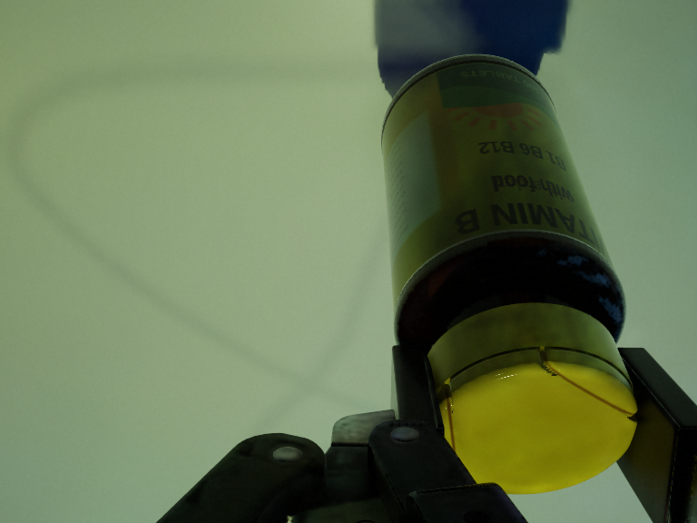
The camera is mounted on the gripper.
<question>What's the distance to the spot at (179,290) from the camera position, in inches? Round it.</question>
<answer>12in</answer>
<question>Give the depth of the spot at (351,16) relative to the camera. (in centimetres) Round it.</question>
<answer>24cm</answer>
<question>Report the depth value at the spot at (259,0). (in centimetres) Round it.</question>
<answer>24cm</answer>
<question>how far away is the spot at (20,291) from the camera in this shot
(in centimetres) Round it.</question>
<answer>32cm</answer>
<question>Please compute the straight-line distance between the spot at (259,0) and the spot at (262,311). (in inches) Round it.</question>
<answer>5in</answer>
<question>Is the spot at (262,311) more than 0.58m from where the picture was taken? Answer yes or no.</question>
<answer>No</answer>
